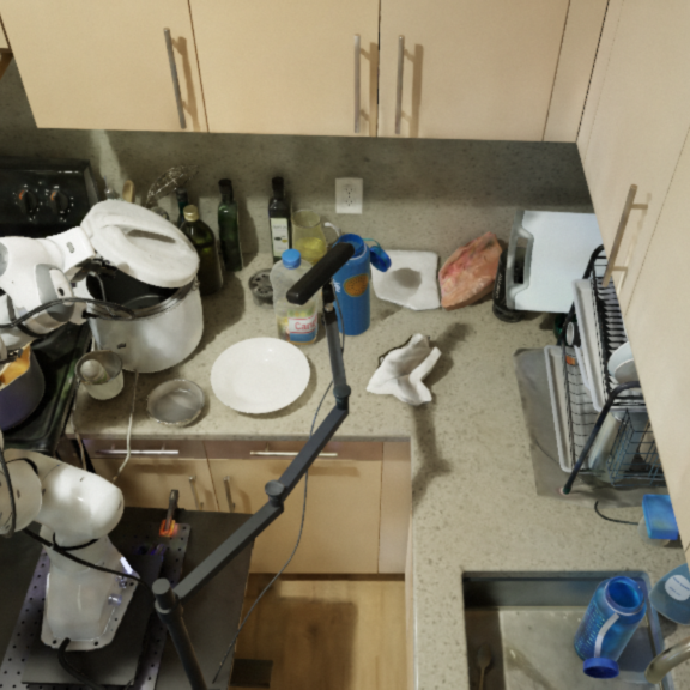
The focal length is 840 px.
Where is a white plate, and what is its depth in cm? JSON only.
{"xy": [278, 374], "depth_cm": 203.9}
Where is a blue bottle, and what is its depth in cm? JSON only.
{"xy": [607, 619], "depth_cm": 158.3}
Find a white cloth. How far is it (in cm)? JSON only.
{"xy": [400, 365], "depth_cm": 202.3}
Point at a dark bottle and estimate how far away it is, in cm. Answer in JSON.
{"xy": [278, 212], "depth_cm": 214.9}
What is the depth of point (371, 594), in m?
2.576
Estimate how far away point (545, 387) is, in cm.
205.7
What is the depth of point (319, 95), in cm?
164.1
